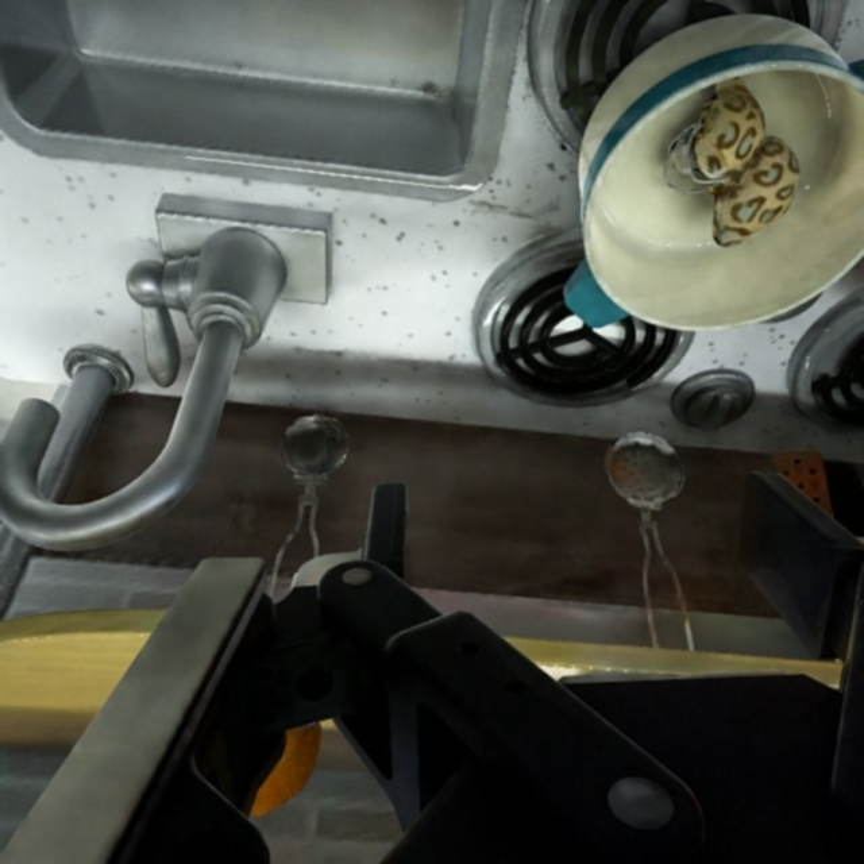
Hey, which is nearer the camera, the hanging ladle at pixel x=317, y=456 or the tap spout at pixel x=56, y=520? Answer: tap spout
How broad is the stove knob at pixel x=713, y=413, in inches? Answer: 1.4
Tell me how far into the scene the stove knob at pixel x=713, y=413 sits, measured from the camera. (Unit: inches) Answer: 19.0
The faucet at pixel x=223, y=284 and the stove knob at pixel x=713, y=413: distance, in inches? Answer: 12.4
